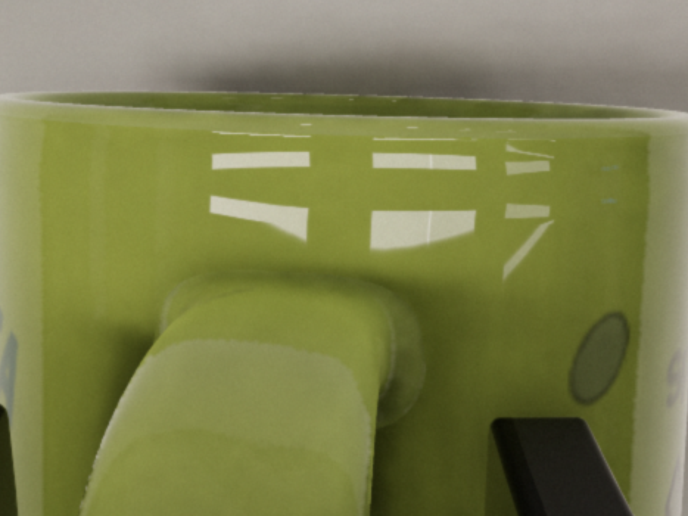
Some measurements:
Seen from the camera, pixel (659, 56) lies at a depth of 166 millimeters.
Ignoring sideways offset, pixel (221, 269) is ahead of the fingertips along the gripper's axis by 11 millimeters.
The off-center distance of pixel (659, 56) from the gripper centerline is 63 millimeters right.
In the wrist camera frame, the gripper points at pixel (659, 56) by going up.
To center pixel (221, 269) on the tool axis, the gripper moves 3 millimeters left and 15 millimeters up.
